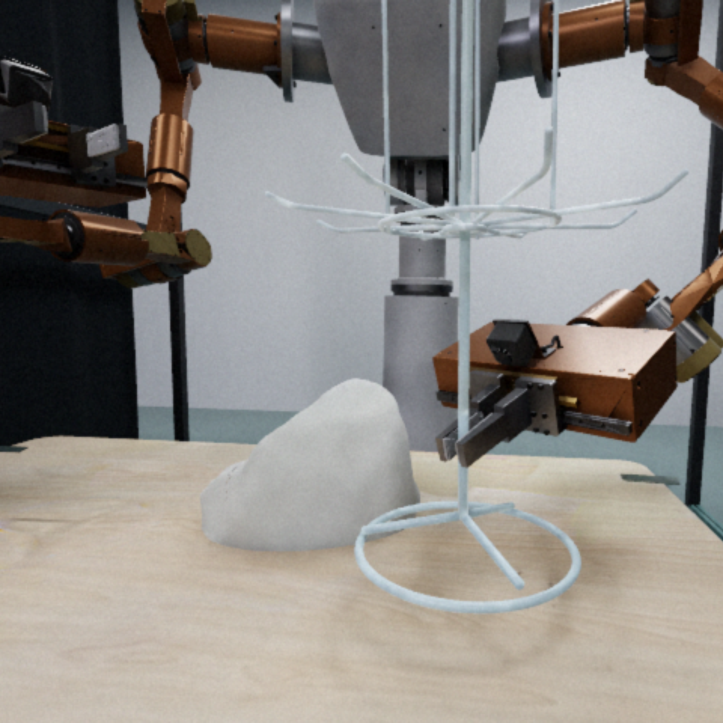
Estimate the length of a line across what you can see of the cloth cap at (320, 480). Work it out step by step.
Physical size ≈ 16.9 cm
Opposite edges: (220, 545), (405, 426)
Size in pixels = √((405 - 220)² + (545 - 426)²) = 220 px
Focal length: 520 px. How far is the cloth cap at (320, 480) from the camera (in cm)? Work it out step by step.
Distance = focal length × physical size / size in pixels = 520 × 16.9 / 220 = 39.9 cm
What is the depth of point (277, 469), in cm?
39.6
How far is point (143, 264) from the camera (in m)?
0.765
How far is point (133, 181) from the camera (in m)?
0.407
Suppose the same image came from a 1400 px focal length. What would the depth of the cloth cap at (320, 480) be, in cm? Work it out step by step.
Distance = focal length × physical size / size in pixels = 1400 × 16.9 / 220 = 107.5 cm
